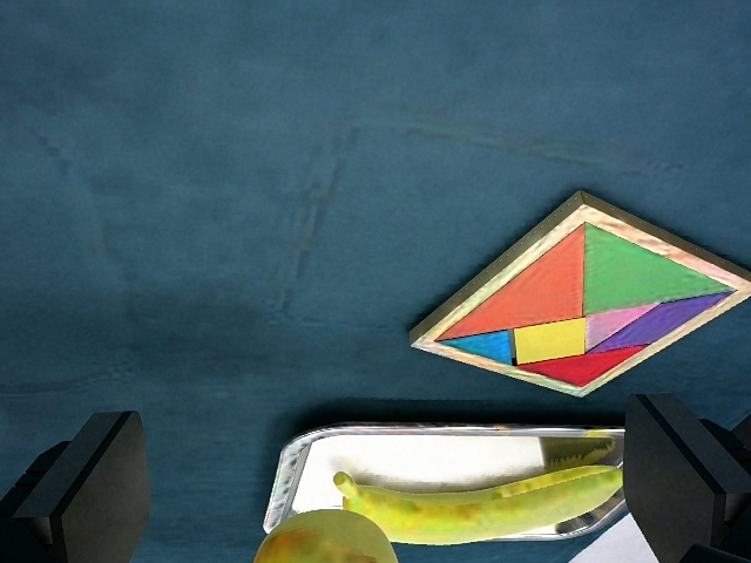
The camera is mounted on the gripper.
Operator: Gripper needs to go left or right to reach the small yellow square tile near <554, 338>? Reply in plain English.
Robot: The lateral correction needed for the small yellow square tile near <554, 338> is to the right.
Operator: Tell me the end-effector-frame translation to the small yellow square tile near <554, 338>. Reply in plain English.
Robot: The hand-frame displacement from the fingertips to the small yellow square tile near <554, 338> is 3.5 inches to the right, 2.6 inches down and 9.7 inches forward.
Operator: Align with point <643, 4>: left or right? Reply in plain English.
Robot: To bring the tool in line with point <643, 4>, nudge it right.
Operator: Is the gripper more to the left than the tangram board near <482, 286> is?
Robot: Yes
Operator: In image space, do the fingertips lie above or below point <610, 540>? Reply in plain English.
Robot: In the image, the fingertips are above point <610, 540>.
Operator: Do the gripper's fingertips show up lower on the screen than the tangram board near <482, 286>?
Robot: Yes.
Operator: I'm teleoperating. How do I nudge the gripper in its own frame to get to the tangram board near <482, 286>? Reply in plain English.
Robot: In the end effector's frame, the offset from the fingertips to the tangram board near <482, 286> is 1.9 inches to the right, 1.2 inches down and 8.4 inches forward.
